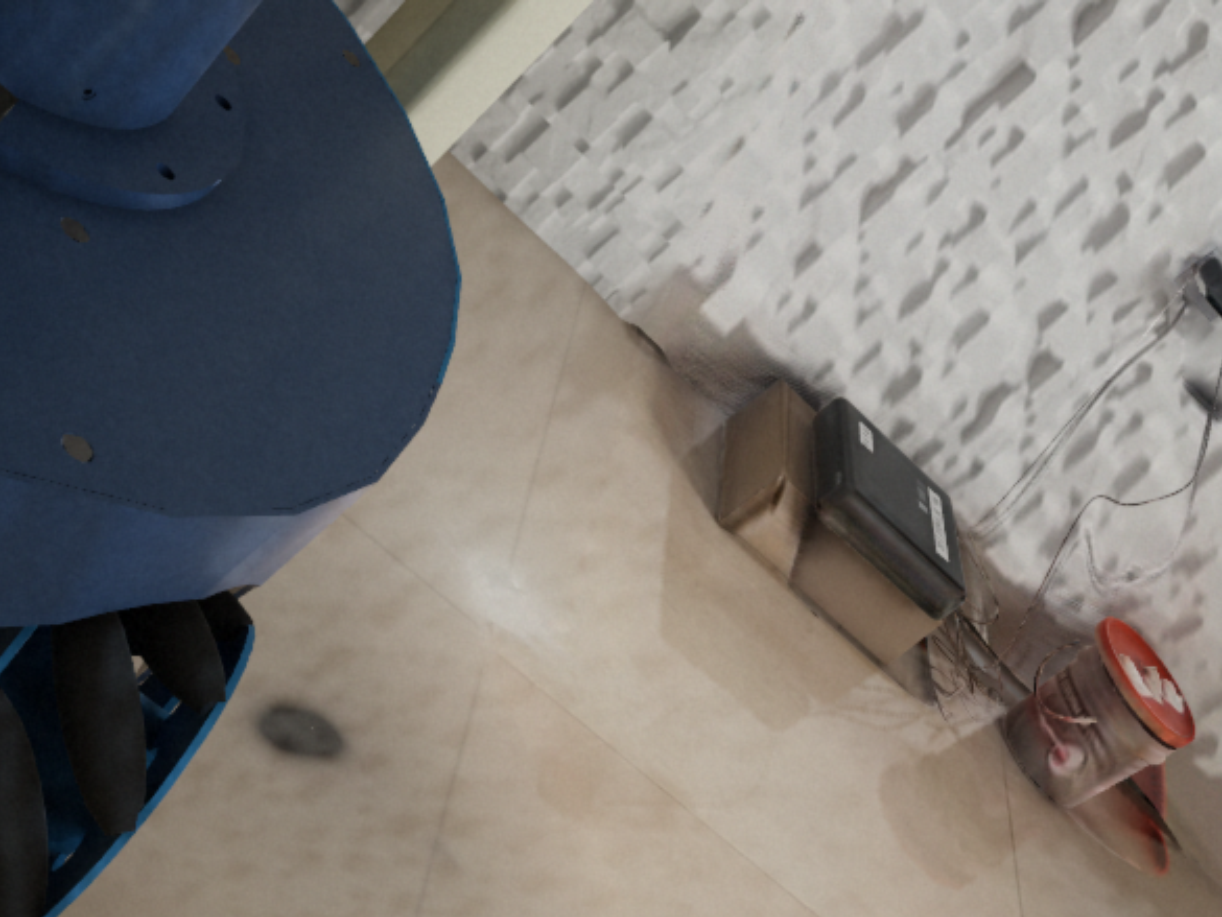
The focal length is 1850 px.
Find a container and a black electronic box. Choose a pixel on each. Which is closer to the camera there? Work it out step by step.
Container: pixel (1181, 727), depth ≈ 194.1 cm
Black electronic box: pixel (890, 523), depth ≈ 170.0 cm
Compare the depths: 170.0 < 194.1
Closer: black electronic box
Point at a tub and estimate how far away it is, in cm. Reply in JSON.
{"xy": [1081, 719], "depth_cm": 187.6}
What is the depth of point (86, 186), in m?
0.725
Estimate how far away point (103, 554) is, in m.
0.661
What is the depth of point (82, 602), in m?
0.681
